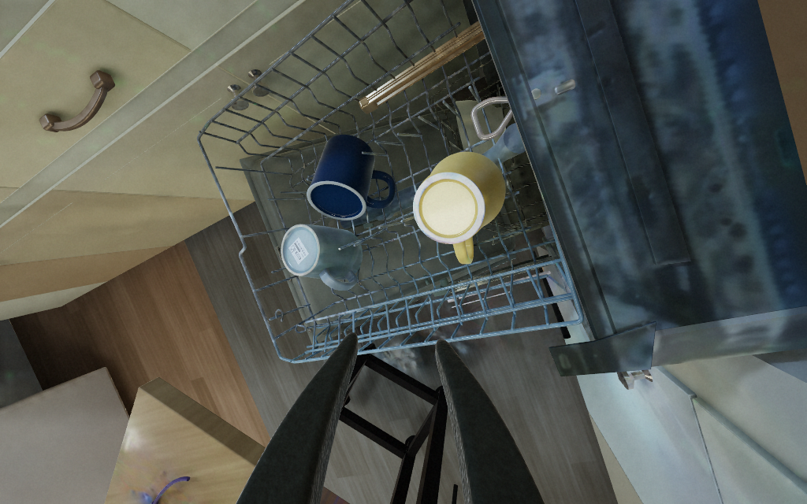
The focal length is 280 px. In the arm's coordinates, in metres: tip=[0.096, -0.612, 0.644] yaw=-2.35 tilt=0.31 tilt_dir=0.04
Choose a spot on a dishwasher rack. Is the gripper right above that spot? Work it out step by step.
Dishwasher rack: pixel (512, 145)
Spot straight below the gripper: (454, 239)
Offset right in the picture ≈ 0.084 m
Offset up in the picture ≈ 0.147 m
Picture right, in the arm's axes = (cos(yaw), sin(yaw)) = (cos(-2.35), sin(-2.35)) = (-0.703, -0.711)
Picture up, in the arm's axes = (-sin(yaw), cos(yaw)) = (0.711, -0.703)
Move = offset right × picture right + offset up × picture up = 0.084 × (-0.703, -0.711) + 0.147 × (0.711, -0.703) = (0.045, -0.163) m
Goal = tip + move = (0.096, -0.612) + (0.045, -0.163) = (0.141, -0.775) m
Distance to move = √(0.045² + (-0.163)²) = 0.169 m
Lined up (within 0.02 m)? 0.169 ≥ 0.02, so no
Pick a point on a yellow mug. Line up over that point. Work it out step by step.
Yellow mug: pixel (480, 187)
Spot straight below the gripper: (454, 239)
Offset right in the picture ≈ 0.047 m
Offset up in the picture ≈ 0.094 m
Picture right, in the arm's axes = (cos(yaw), sin(yaw)) = (cos(-2.35), sin(-2.35)) = (-0.703, -0.711)
Picture up, in the arm's axes = (-sin(yaw), cos(yaw)) = (0.711, -0.703)
Move = offset right × picture right + offset up × picture up = 0.047 × (-0.703, -0.711) + 0.094 × (0.711, -0.703) = (0.034, -0.099) m
Goal = tip + move = (0.096, -0.612) + (0.034, -0.099) = (0.130, -0.711) m
Distance to move = √(0.034² + (-0.099)²) = 0.105 m
Lined up already (within 0.02 m)? 0.105 ≥ 0.02, so no
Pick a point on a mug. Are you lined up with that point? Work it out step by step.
Mug: pixel (321, 261)
Spot straight below the gripper: (454, 239)
Offset right in the picture ≈ -0.162 m
Offset up in the picture ≈ 0.002 m
Picture right, in the arm's axes = (cos(yaw), sin(yaw)) = (cos(-2.35), sin(-2.35)) = (-0.703, -0.711)
Picture up, in the arm's axes = (-sin(yaw), cos(yaw)) = (0.711, -0.703)
Move = offset right × picture right + offset up × picture up = -0.162 × (-0.703, -0.711) + 0.002 × (0.711, -0.703) = (0.115, 0.114) m
Goal = tip + move = (0.096, -0.612) + (0.115, 0.114) = (0.211, -0.498) m
Distance to move = √(0.115² + 0.114²) = 0.162 m
Lined up (within 0.02 m)? 0.162 ≥ 0.02, so no
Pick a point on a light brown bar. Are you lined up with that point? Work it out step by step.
Light brown bar: pixel (400, 83)
Spot straight below the gripper: (454, 239)
Offset right in the picture ≈ -0.064 m
Offset up in the picture ≈ 0.250 m
Picture right, in the arm's axes = (cos(yaw), sin(yaw)) = (cos(-2.35), sin(-2.35)) = (-0.703, -0.711)
Picture up, in the arm's axes = (-sin(yaw), cos(yaw)) = (0.711, -0.703)
Move = offset right × picture right + offset up × picture up = -0.064 × (-0.703, -0.711) + 0.250 × (0.711, -0.703) = (0.223, -0.130) m
Goal = tip + move = (0.096, -0.612) + (0.223, -0.130) = (0.319, -0.742) m
Distance to move = √(0.223² + (-0.130)²) = 0.258 m
Lined up (within 0.02 m)? 0.258 ≥ 0.02, so no
